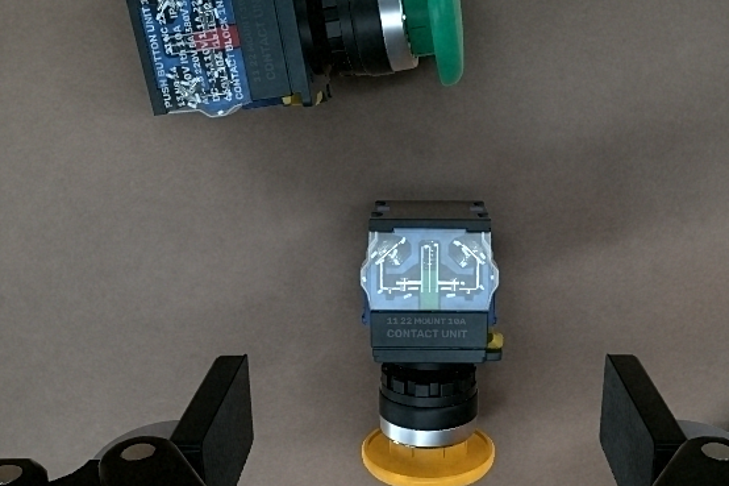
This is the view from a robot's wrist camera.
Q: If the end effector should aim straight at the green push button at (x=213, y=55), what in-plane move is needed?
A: left by 5.2cm, then up by 6.8cm
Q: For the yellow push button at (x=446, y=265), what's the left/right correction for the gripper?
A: right by 0.6cm
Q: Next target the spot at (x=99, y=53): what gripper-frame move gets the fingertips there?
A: left by 9.2cm, then up by 6.7cm, then forward by 6.8cm
